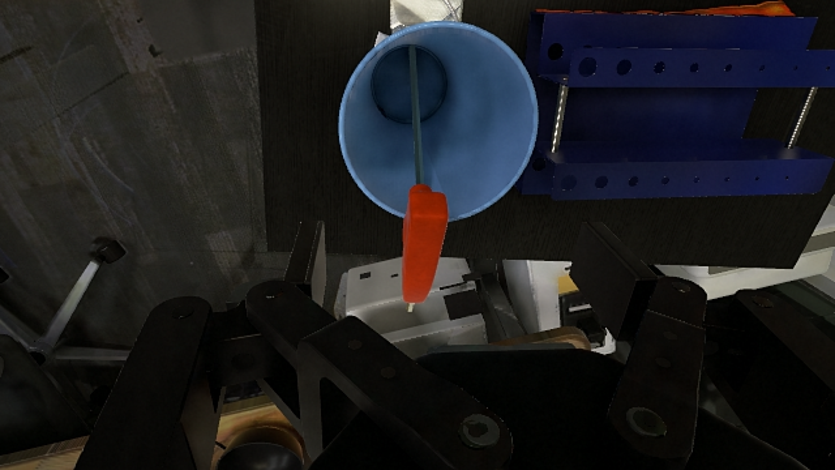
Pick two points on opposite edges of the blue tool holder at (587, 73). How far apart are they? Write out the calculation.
Real size ≈ 12.0 cm
Edge pixels: (671, 12), (676, 197)
Size in the image = √((676 − 671)² + (197 − 12)²) = 185 px
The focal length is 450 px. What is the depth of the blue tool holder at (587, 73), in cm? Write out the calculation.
Distance = focal length × real size ÷ size in the image = 450 × 12.0 ÷ 185 = 29.2 cm
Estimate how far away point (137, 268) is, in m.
1.396
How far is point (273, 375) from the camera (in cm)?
10.4
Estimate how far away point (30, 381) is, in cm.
99.7
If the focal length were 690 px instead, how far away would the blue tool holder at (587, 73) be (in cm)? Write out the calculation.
Distance = focal length × real size ÷ size in the image = 690 × 12.0 ÷ 185 = 44.8 cm
